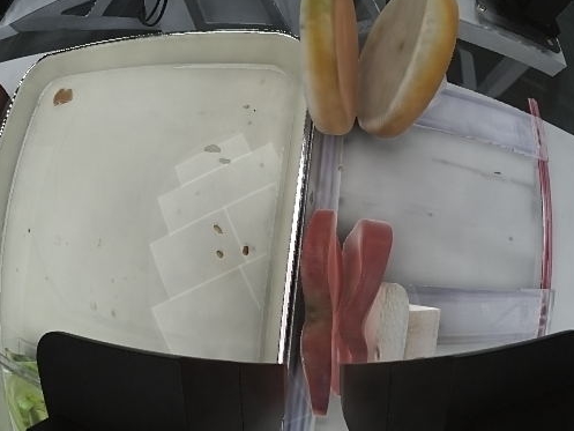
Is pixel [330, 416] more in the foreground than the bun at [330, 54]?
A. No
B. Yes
A.
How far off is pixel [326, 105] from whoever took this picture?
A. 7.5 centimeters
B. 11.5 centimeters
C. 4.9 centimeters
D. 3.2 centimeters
B.
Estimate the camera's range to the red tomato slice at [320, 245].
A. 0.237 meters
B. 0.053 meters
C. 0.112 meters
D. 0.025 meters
C.
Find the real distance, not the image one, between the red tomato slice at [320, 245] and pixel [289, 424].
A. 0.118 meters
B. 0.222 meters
A.
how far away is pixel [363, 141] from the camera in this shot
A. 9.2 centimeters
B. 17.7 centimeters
B.
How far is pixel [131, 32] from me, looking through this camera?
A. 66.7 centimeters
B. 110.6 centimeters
B.
